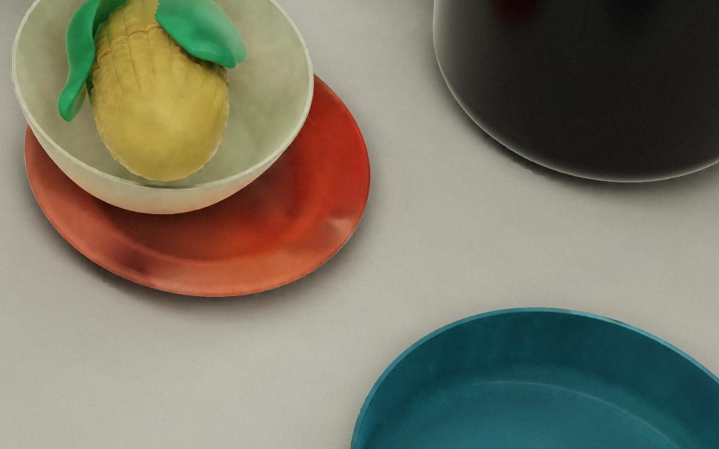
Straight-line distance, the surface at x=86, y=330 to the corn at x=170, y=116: 7 centimeters.
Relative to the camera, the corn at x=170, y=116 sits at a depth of 63 centimeters.
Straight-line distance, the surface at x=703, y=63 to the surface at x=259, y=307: 14 centimeters.
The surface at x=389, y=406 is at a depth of 65 centimeters.
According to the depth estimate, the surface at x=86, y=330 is 66 centimeters from the camera.
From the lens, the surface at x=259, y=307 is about 68 centimeters away.
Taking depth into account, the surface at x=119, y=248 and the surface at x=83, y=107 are 5 centimeters apart.
